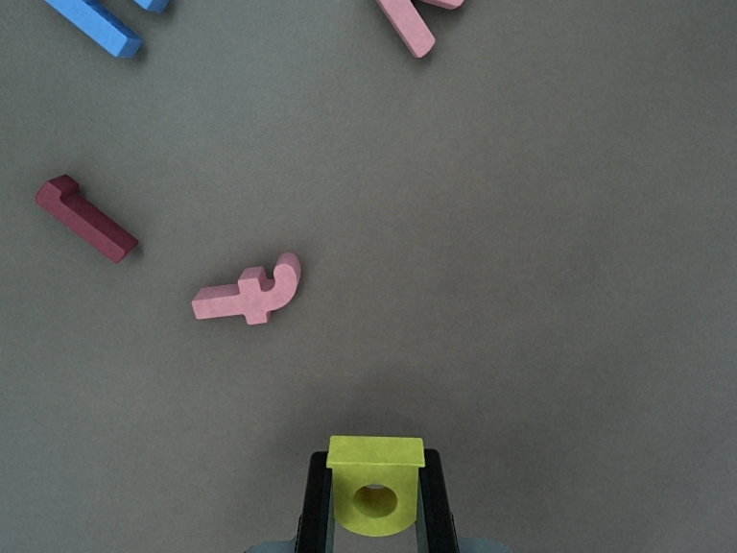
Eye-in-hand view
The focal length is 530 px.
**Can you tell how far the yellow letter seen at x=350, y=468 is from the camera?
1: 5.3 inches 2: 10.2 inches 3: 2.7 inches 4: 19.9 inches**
1: 5.3 inches

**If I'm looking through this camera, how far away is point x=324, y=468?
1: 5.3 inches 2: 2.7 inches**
1: 5.3 inches

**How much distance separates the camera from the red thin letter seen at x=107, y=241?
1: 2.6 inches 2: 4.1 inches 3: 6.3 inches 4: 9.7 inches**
3: 6.3 inches

